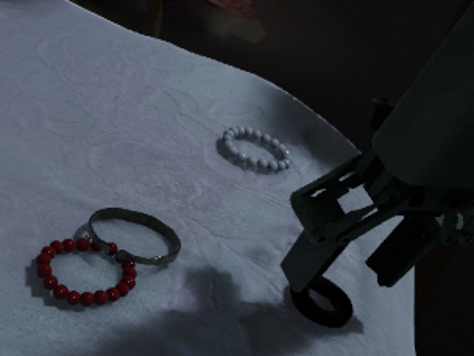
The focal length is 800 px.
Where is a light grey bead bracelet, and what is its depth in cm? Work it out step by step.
Pixel: (237, 153)
Opposite edges: (223, 136), (291, 163)
Apparent size = √((291 − 223)² + (163 − 136)²) = 73 px
Physical size ≈ 6.4 cm
Distance from the camera = focal length × physical size ÷ apparent size = 800 × 6.4 ÷ 73 = 70.1 cm
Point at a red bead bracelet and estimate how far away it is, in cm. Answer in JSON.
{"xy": [60, 291], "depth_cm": 45.9}
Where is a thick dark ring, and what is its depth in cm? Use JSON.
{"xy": [342, 317], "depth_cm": 52.2}
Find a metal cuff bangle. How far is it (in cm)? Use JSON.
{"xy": [176, 244], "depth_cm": 53.3}
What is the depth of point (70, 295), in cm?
45.9
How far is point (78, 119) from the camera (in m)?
0.668
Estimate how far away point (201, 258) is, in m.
0.539
